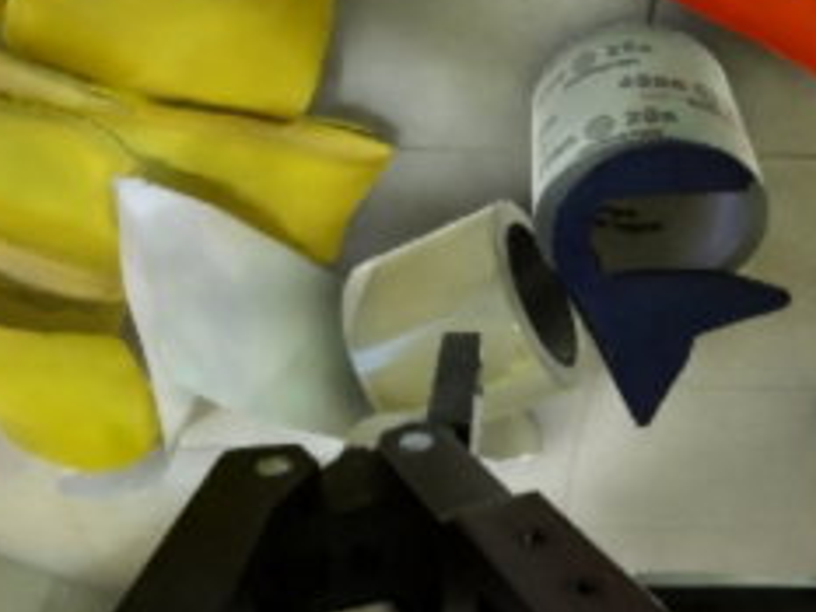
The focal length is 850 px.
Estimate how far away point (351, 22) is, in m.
0.216
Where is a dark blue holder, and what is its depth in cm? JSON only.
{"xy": [649, 127], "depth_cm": 18.1}
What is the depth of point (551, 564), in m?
0.088
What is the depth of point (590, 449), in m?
0.348
